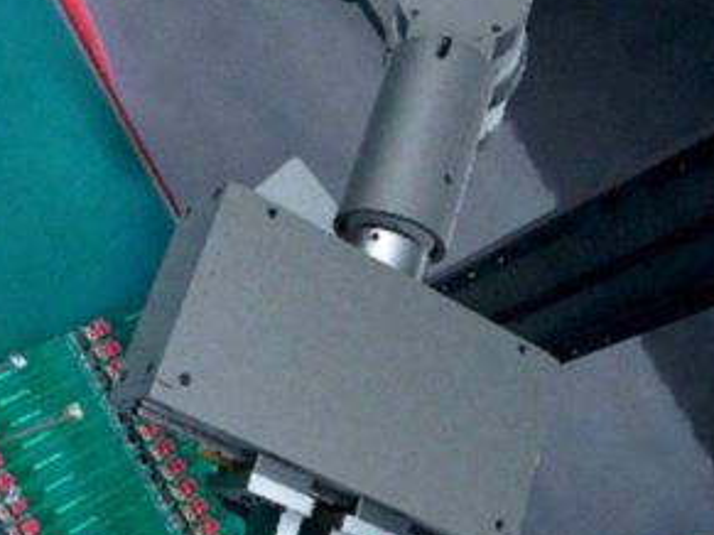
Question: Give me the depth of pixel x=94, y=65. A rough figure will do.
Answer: 52 cm from the camera.

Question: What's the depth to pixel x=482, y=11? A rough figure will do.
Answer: It's 41 cm away.

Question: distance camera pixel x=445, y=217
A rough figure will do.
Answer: The depth is 37 cm.

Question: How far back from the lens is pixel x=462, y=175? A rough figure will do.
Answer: 38 cm, roughly.

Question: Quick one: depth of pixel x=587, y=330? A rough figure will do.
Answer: Roughly 98 cm.

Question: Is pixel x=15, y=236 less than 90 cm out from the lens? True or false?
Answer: True.

